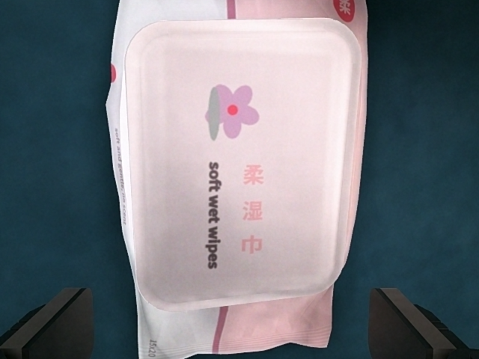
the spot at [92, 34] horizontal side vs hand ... left
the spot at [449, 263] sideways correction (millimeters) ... 113 to the right
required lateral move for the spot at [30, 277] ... left
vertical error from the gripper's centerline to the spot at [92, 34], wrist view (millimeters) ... 95 up
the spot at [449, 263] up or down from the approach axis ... down
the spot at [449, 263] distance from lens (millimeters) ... 213
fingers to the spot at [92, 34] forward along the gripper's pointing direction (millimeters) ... 43
